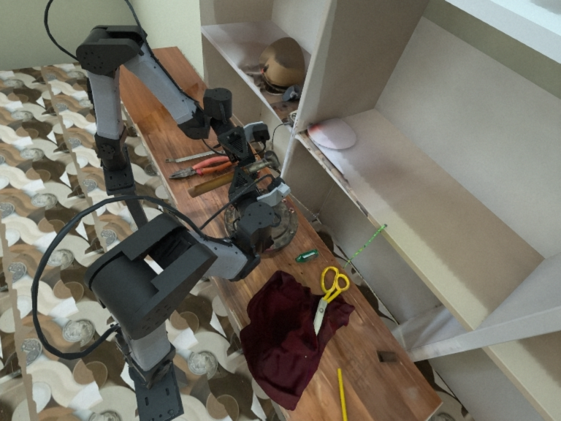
the pale pinkish-white disc near x=334, y=127 observed depth = 80.8 centimetres
depth reading for the brownish-gold disc near x=276, y=76 = 91.4 centimetres
the brownish-gold disc near x=276, y=76 to the hammer near x=220, y=181 straight line = 46.7 centimetres
the hammer near x=220, y=181 camera distance = 67.1 centimetres
the maroon cloth near x=262, y=346 camera distance = 64.9 centimetres
Distance (point x=128, y=308, the yellow handled scissors near x=318, y=321) = 52.0 centimetres
sensor-to-orange handled pliers near x=191, y=172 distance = 90.7 centimetres
the yellow handled scissors near x=318, y=321 depth from viewpoint = 70.6 centimetres
